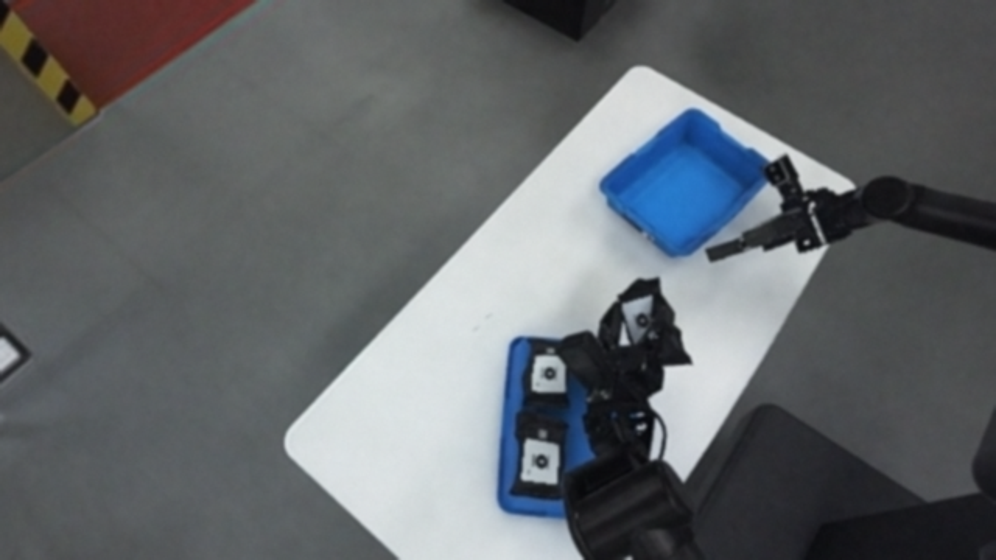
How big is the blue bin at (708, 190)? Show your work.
True size ≈ 24.3 cm
Edges: (647, 141), (728, 222)
Size in the image = √((728 − 647)² + (222 − 141)²) = 115 px
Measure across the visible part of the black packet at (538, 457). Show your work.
True size ≈ 13.3 cm
Edges: (536, 499), (542, 413)
Size in the image = √((542 − 536)² + (499 − 413)²) = 86 px
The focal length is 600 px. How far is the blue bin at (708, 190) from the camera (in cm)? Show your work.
Depth = focal length × true size ÷ size in the image = 600 × 24.3 ÷ 115 = 126.8 cm
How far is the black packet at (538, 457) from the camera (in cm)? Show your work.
Depth = focal length × true size ÷ size in the image = 600 × 13.3 ÷ 86 = 92.8 cm
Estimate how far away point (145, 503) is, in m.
1.72
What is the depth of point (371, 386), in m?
1.10
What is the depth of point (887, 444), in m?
1.84
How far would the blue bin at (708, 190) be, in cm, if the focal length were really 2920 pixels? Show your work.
Depth = focal length × true size ÷ size in the image = 2920 × 24.3 ÷ 115 = 617.0 cm
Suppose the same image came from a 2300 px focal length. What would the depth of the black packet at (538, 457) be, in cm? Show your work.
Depth = focal length × true size ÷ size in the image = 2300 × 13.3 ÷ 86 = 355.7 cm
